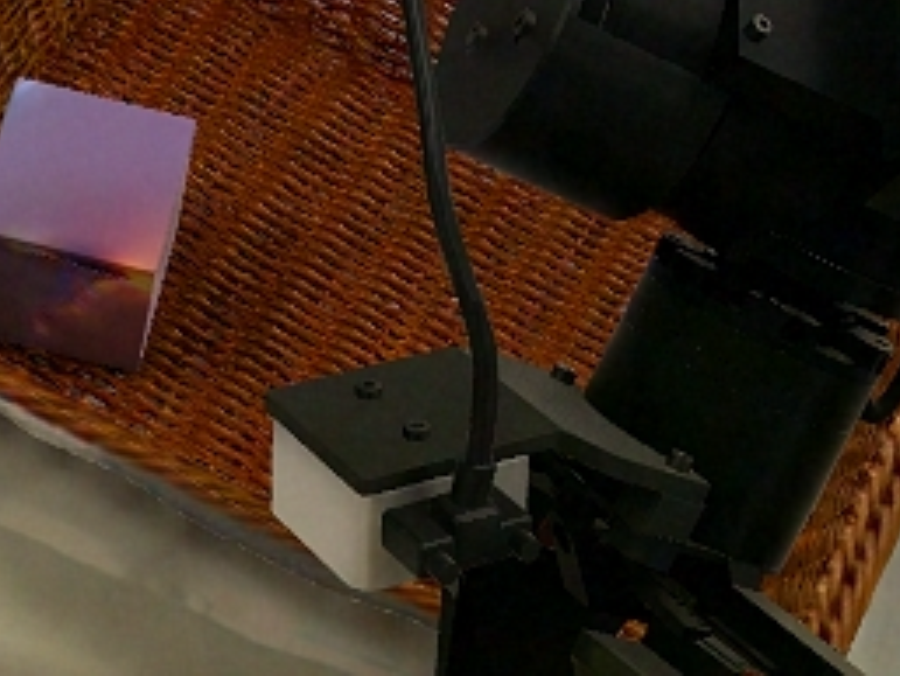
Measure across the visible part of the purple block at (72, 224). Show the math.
True size ~ 8.1 cm
Edge pixels: (43, 349), (103, 98)
Apparent size = sqrt((103 - 43)**2 + (349 - 98)**2) = 258 px
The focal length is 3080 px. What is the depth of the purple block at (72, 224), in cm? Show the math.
Depth = focal length * true size / apparent size = 3080 * 8.1 / 258 = 96.7 cm
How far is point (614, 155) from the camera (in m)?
0.635
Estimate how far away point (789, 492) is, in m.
0.665
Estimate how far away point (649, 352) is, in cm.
66.5
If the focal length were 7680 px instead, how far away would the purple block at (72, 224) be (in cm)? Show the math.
Depth = focal length * true size / apparent size = 7680 * 8.1 / 258 = 241.1 cm
